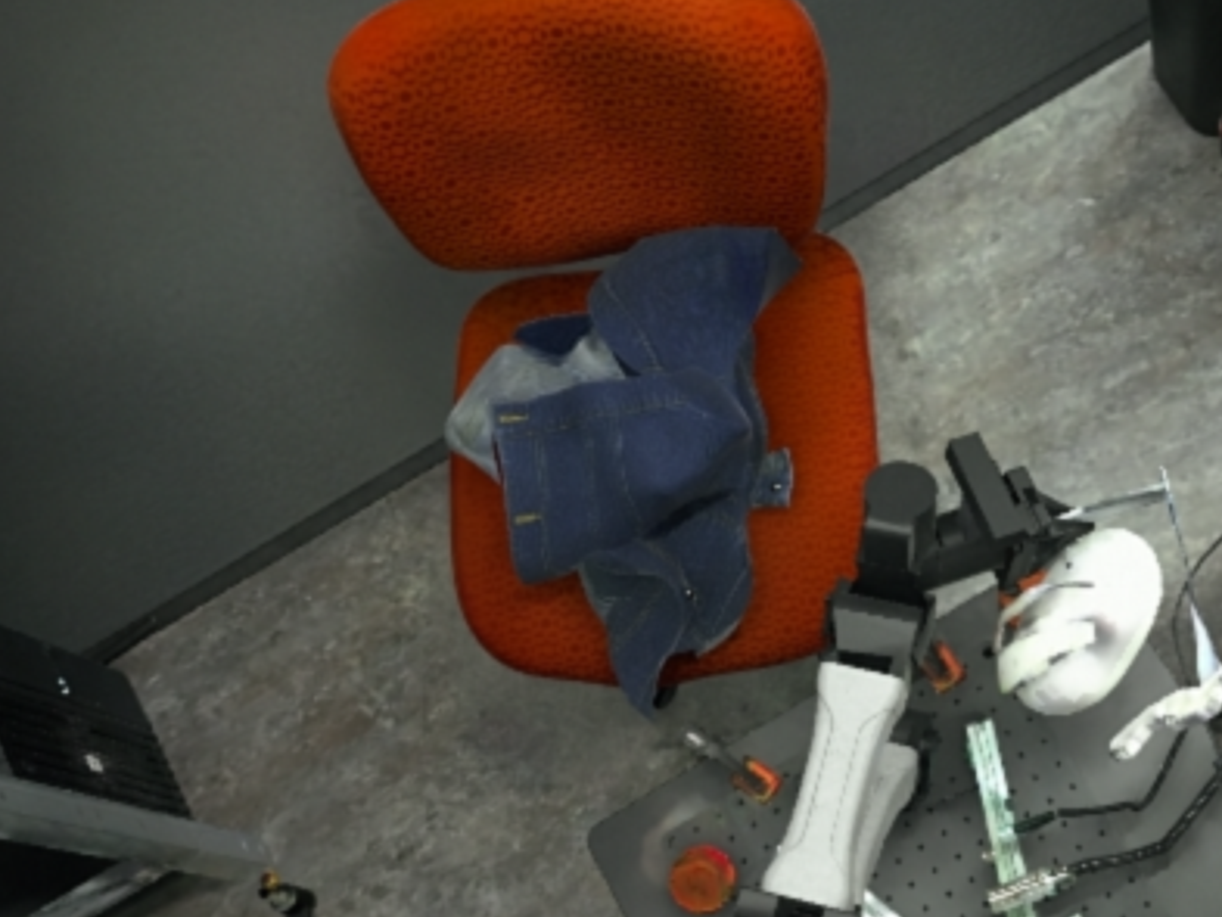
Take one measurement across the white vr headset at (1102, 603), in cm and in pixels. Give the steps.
Real span ≈ 16.7 cm
Opposite edges: (1013, 692), (1153, 553)
Span in pixels = √((1153 - 1013)² + (692 - 553)²) = 197 px
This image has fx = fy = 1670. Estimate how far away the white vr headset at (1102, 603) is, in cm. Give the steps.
Depth = focal length · real span / span in pixels = 1670 · 16.7 / 197 = 141.6 cm
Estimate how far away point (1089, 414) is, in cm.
246.6
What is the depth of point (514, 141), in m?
1.67
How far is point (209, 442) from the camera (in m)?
2.63
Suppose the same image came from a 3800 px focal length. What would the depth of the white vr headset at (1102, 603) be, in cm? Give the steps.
Depth = focal length · real span / span in pixels = 3800 · 16.7 / 197 = 322.1 cm
